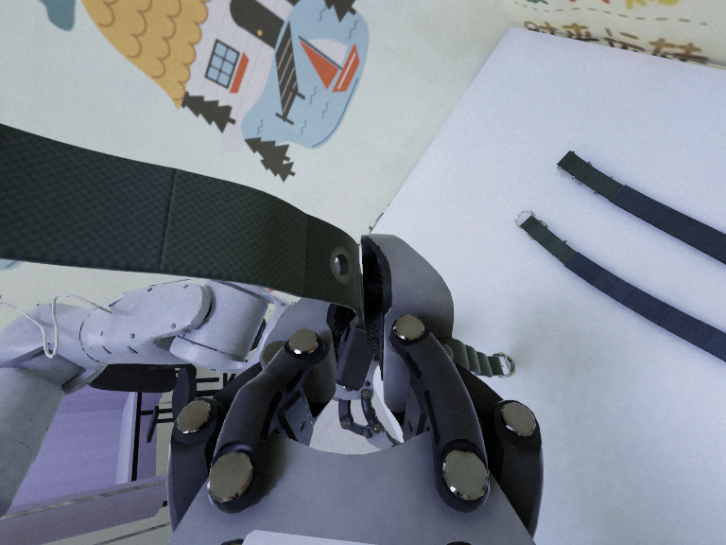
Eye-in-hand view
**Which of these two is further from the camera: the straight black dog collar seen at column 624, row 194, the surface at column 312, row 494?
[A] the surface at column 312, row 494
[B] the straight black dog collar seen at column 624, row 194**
B

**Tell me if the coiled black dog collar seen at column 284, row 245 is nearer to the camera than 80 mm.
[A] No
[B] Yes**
B

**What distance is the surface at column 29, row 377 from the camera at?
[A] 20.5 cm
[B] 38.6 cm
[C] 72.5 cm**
B

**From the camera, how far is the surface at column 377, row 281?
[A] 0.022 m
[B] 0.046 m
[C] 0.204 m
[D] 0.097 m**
D

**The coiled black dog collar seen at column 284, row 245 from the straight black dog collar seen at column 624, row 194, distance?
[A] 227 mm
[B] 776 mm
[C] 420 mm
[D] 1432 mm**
C

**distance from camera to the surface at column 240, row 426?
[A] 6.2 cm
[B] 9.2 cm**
A

